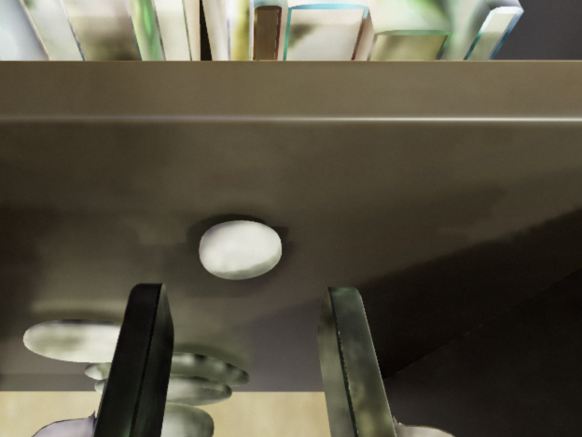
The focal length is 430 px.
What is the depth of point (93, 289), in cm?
15.7
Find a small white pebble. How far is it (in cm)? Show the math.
Position in the image: (253, 245)
Edges: (199, 253), (281, 246)
Span in the image = √((281 - 199)² + (253 - 246)²) = 82 px
Physical span ≈ 2.0 cm
Distance from the camera = focal length · physical span / span in the image = 430 · 2.0 / 82 = 10.5 cm
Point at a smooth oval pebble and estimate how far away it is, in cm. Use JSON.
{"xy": [102, 333], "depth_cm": 17.7}
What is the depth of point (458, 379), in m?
0.216
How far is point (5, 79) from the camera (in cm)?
8.4
